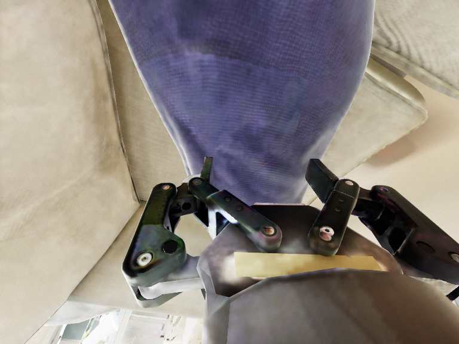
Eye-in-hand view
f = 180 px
Operator: pointing at point 395,79: required horizontal and vertical move
Robot: Right by 0.293 meters / up by 0.061 meters.
Operator: Euclidean distance, fingertips → point 51,85?
Robot: 0.236 meters.
Operator: What move in the gripper's own frame would carry the fingertips to point 168,175?
Robot: Left by 0.187 meters / down by 0.168 meters / forward by 0.256 meters.
Operator: What forward advance puts the fingertips level with point 395,79?
Robot: 0.219 meters.
